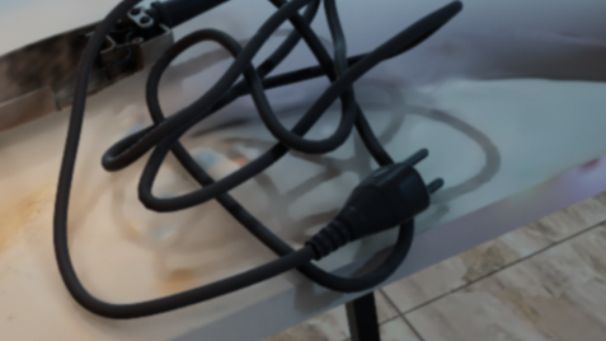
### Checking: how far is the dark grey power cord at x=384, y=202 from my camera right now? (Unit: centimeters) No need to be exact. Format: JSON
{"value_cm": 35}

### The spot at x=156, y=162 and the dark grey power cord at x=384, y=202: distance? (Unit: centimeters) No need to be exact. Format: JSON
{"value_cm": 9}

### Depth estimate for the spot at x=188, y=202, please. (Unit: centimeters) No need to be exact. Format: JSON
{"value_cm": 36}

